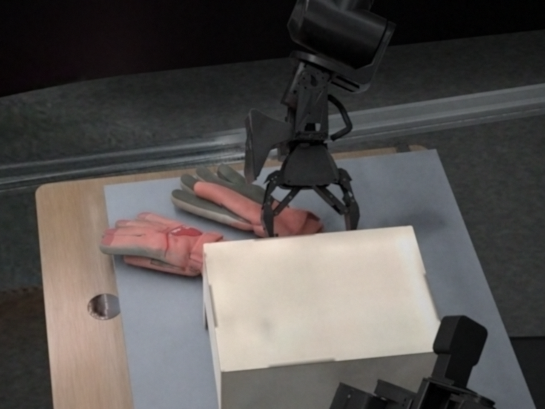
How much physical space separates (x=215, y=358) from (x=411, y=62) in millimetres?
1690

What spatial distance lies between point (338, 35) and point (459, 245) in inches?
14.56

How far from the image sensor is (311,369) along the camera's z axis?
64.20 inches

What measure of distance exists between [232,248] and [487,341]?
0.369m

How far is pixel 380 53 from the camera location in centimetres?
179.9

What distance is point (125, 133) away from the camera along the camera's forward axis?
306.6 cm

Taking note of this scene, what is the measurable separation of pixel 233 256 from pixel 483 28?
1402 mm

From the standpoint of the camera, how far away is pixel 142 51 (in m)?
2.851

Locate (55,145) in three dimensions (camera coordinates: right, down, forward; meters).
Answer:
(-0.470, -0.129, 3.037)

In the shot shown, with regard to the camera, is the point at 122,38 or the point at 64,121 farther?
the point at 64,121

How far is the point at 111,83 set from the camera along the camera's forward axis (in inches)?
125.47

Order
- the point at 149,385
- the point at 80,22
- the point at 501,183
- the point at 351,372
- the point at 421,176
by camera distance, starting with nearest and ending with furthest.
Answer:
the point at 351,372
the point at 149,385
the point at 421,176
the point at 80,22
the point at 501,183

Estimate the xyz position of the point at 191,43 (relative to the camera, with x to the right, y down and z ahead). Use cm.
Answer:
(-16.4, -32.8, 285.5)

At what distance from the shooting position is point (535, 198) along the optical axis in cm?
293.8

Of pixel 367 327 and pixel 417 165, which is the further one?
pixel 417 165

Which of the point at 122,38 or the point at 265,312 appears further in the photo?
the point at 122,38

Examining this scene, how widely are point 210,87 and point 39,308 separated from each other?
734mm

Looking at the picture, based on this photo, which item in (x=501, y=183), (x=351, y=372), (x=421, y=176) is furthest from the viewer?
(x=501, y=183)

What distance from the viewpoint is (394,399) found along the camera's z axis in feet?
5.002

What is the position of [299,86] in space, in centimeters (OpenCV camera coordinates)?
(3.4, -14.9, 178.0)

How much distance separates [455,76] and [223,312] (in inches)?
65.82

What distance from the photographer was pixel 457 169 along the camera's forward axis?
299.8cm

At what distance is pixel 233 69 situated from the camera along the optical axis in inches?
127.10
